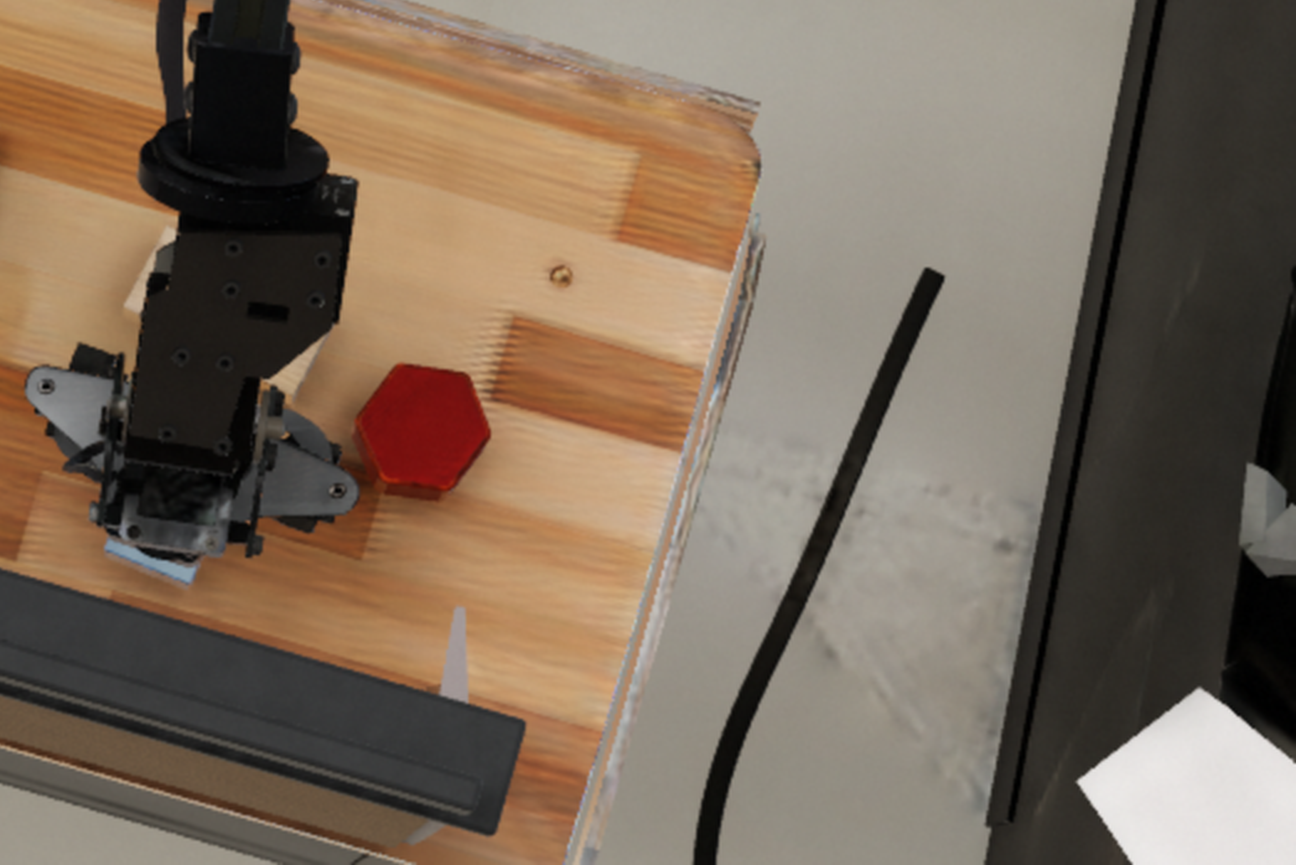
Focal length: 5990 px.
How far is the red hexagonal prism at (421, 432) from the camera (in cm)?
186.6
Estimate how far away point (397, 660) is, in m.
1.895
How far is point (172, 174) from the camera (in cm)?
159.3
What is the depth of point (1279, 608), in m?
1.905
